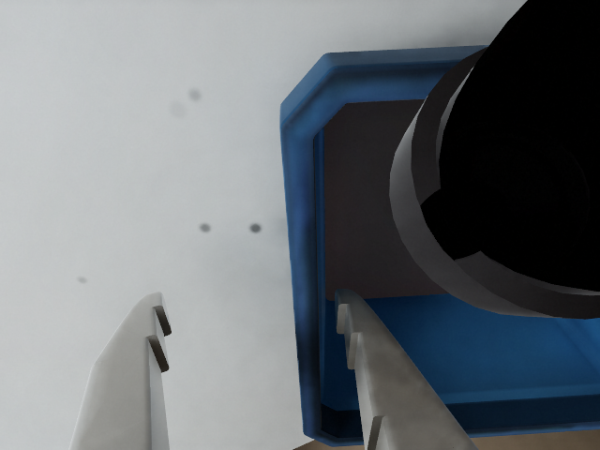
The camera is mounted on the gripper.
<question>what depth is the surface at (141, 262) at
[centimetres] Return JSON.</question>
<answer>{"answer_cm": 14.3}</answer>
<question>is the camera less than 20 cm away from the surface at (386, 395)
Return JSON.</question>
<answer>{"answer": true}</answer>
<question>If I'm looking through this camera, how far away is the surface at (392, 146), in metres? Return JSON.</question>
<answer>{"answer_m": 0.118}</answer>
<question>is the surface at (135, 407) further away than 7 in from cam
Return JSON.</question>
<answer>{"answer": false}</answer>
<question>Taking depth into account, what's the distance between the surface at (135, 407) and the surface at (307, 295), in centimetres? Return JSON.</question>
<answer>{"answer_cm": 3.9}</answer>
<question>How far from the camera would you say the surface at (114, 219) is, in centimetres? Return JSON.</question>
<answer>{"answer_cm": 13.2}</answer>
